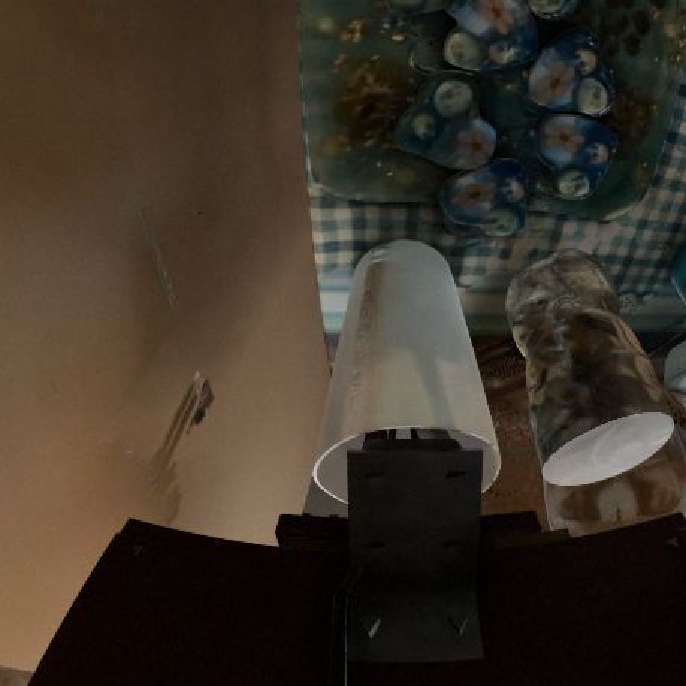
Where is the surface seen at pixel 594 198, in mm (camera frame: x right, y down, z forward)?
(146, -83, 191)

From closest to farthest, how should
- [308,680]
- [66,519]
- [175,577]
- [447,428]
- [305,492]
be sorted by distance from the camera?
[308,680], [175,577], [447,428], [66,519], [305,492]

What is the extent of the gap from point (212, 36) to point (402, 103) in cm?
39.1

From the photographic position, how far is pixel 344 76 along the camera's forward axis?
16.4 centimetres

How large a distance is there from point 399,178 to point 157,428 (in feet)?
1.349

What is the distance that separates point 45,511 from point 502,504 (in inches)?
14.64

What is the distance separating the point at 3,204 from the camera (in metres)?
0.208

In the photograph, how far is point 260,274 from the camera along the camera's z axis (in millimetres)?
706

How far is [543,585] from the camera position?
74 millimetres

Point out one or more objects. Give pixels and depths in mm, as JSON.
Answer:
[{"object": "blue charm", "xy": [493, 32], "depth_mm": 131}]

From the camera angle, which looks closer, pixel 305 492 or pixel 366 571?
pixel 366 571

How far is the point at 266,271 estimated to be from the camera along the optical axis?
731 millimetres

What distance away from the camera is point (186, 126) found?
40.0cm

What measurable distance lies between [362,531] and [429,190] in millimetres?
181

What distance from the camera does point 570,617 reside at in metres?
0.064

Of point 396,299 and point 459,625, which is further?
point 396,299

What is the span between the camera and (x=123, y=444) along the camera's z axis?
0.391 m

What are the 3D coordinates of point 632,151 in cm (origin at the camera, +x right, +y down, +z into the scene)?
(16.2, -10.5, 16.6)
